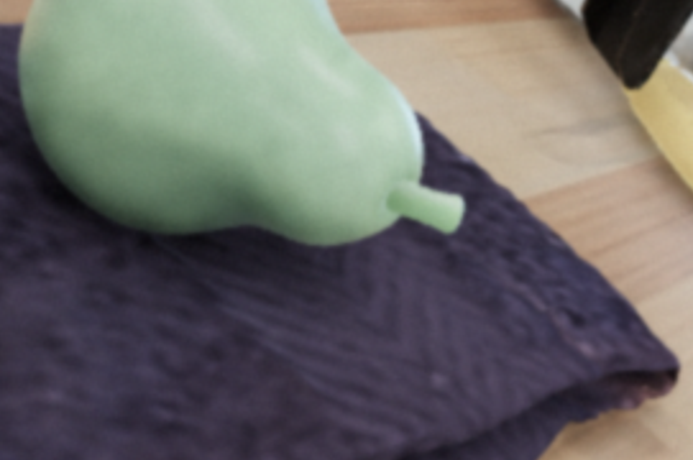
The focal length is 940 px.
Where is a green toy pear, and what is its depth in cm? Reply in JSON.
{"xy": [149, 31], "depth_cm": 9.7}
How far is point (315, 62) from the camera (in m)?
0.10
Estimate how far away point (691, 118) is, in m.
0.21
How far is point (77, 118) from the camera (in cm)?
10.3
